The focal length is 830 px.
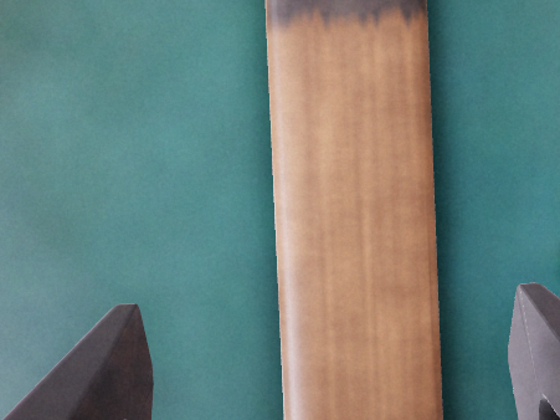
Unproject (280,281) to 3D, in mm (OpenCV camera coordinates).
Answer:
(0, 12, 137)

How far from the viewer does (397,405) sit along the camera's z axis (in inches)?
5.33

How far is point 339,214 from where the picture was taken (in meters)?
0.134

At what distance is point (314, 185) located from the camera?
135mm

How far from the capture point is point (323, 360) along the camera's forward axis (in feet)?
0.444

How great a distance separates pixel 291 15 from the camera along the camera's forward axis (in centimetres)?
13.4

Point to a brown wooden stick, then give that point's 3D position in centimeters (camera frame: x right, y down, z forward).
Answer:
(338, 193), at (1.0, -0.3, 13.4)

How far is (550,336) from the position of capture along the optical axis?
3.63 inches

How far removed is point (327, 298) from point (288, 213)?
0.050 feet

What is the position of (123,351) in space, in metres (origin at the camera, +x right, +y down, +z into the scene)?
(-0.018, 0.017, 0.099)

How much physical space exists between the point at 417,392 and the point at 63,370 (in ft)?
0.216

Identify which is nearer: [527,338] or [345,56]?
[527,338]

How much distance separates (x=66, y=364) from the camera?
0.091 meters

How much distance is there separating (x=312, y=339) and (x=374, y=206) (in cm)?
2.4

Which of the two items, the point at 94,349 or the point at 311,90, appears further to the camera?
the point at 311,90

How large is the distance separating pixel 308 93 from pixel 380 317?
0.125 feet

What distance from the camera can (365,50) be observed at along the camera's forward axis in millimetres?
134
